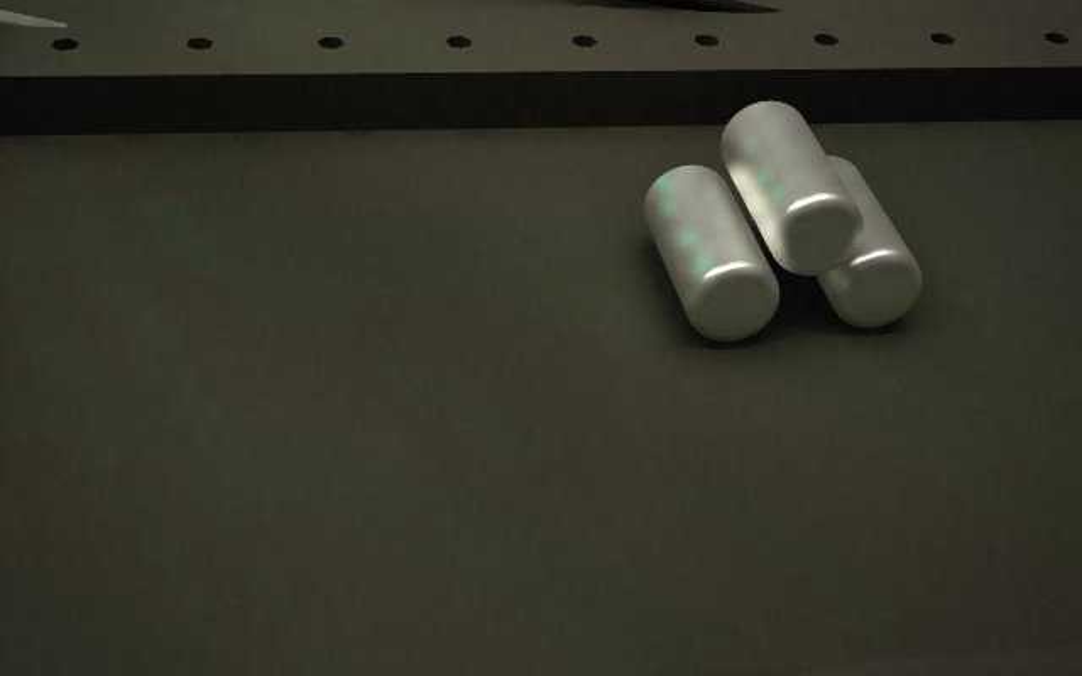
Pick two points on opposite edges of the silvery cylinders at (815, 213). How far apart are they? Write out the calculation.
True size ≈ 4.5 cm
Endpoints: (748, 106), (886, 324)
Size in pixels = sqrt((886 - 748)^2 + (324 - 106)^2) = 258 px
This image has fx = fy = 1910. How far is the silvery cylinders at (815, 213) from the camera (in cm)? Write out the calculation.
Depth = focal length * true size / size in pixels = 1910 * 4.5 / 258 = 33.3 cm
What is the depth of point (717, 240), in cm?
31.8
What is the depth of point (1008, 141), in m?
0.389
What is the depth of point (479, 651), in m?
0.258
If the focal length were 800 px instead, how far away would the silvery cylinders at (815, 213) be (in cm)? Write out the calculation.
Depth = focal length * true size / size in pixels = 800 * 4.5 / 258 = 14.0 cm
